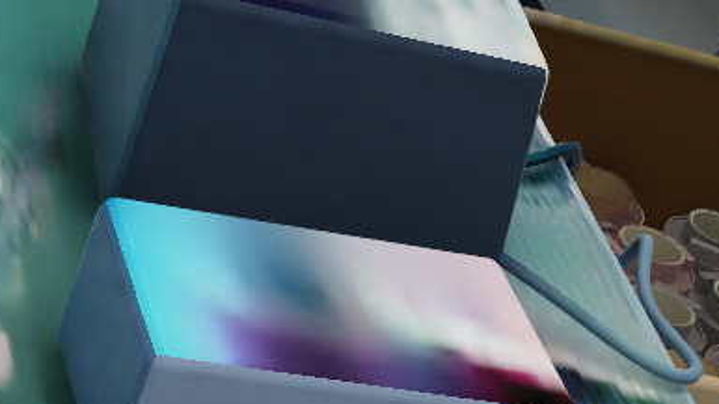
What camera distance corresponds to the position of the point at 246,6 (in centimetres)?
67.8

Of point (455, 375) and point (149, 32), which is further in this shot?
point (149, 32)

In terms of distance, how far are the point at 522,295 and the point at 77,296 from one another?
0.169 m

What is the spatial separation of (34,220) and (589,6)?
7.603 feet

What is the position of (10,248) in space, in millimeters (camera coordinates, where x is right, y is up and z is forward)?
(-93, -12, 685)

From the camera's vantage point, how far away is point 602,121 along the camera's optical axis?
140.4 cm

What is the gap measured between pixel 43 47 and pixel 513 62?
0.167 meters

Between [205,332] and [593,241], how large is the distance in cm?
23.9

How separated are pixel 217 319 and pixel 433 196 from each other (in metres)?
0.133

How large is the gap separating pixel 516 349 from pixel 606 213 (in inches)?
29.20

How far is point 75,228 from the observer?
2.315ft

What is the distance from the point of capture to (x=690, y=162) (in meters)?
1.426

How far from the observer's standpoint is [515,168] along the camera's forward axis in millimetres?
718

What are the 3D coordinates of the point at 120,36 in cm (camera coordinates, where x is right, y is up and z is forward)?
(-6.8, 4.7, 73.4)

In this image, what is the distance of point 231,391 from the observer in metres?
0.590

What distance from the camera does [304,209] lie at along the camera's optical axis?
71.4 centimetres

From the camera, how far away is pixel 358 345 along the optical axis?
0.611 m

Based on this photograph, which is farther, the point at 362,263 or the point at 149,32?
the point at 149,32

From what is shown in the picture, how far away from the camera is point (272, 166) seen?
0.705 meters

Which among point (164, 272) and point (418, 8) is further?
point (418, 8)

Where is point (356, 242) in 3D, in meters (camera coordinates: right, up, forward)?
(-0.001, -0.010, 0.655)
